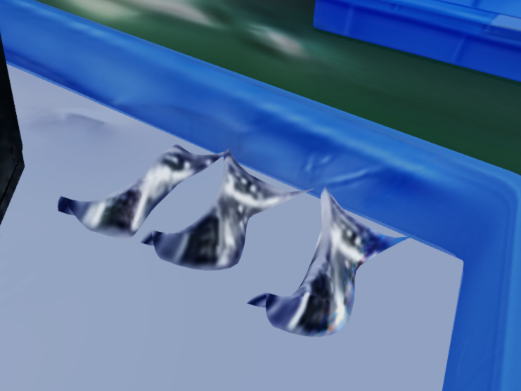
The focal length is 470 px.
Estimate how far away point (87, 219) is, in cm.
27.8
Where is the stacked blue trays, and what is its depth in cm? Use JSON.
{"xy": [442, 24], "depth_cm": 57.1}
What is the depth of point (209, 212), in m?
0.274
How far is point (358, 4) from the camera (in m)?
0.606
